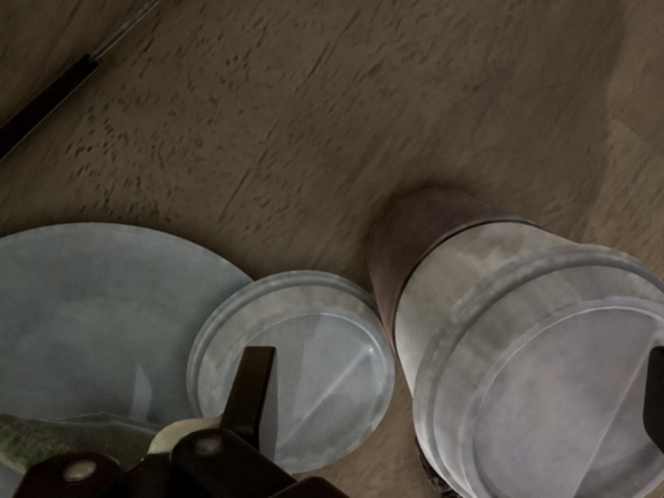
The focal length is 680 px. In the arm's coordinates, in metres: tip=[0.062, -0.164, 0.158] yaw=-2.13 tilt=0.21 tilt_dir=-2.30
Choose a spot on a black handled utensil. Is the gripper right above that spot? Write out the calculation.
Black handled utensil: pixel (20, 122)
Spot straight below the gripper: (341, 203)
Offset right in the image ≈ -0.117 m
Offset up in the image ≈ 0.041 m
Image right, in the arm's axes = (cos(yaw), sin(yaw)) = (cos(-2.13), sin(-2.13)) = (-0.531, -0.848)
Image up, in the arm's axes = (-sin(yaw), cos(yaw)) = (0.848, -0.531)
Move = offset right * image right + offset up * image up = -0.117 * (-0.531, -0.848) + 0.041 * (0.848, -0.531) = (0.097, 0.077) m
Goal = tip + move = (0.062, -0.164) + (0.097, 0.077) = (0.159, -0.087) m
Distance to move = sqrt(0.097^2 + 0.077^2) = 0.124 m
Lined up (within 0.02 m)? 0.124 >= 0.02, so no
